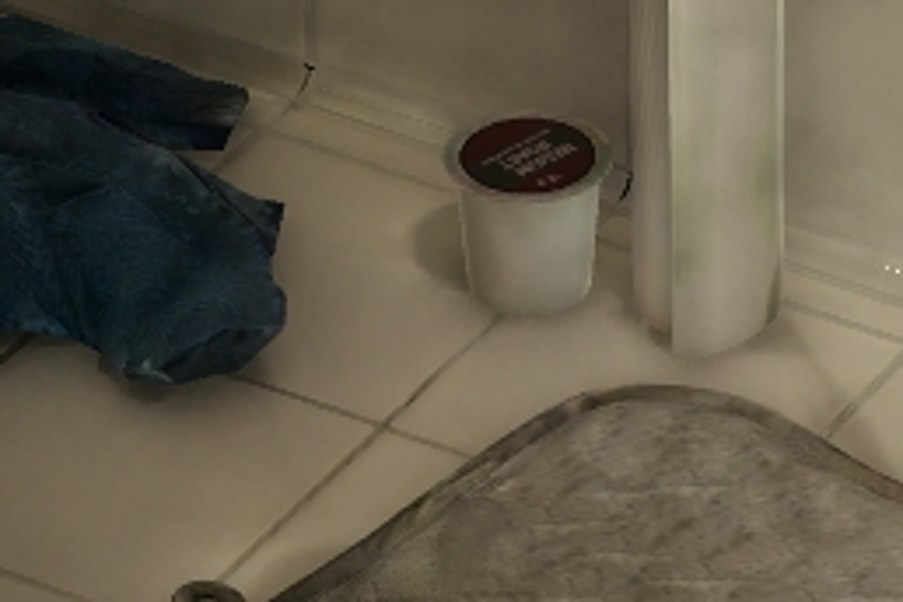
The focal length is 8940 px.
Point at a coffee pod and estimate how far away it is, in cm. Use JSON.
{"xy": [509, 169], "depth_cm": 256.9}
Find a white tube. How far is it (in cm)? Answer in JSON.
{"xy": [729, 250], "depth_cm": 255.6}
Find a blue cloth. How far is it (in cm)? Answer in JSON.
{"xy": [201, 257], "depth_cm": 257.0}
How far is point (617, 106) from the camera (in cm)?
262.7
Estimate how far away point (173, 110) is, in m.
2.65
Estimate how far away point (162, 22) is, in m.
2.70
